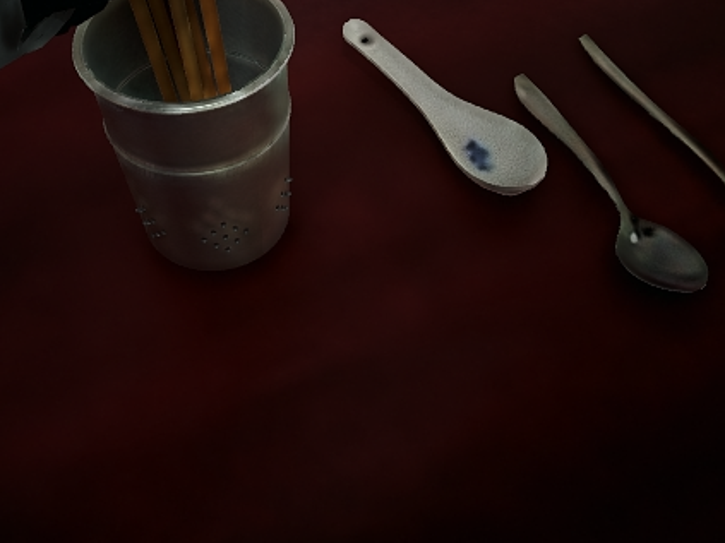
Give me the depth of the white ceramic spoon at pixel (518, 165). A rough figure will do. Don't use digits.
Forty-six centimetres.
How far is the white ceramic spoon at pixel (518, 165) from the surface at (225, 71)? A rough figure will do. Don't use digits.
Seventeen centimetres.
What is the distance between the camera and the surface at (115, 95)? A rough figure will do. Don't use digits.
Thirty-four centimetres.
Length of the straight line joining the surface at (191, 11) and the surface at (220, 250)? A rough figure will do. Don't use digits.
Ten centimetres.
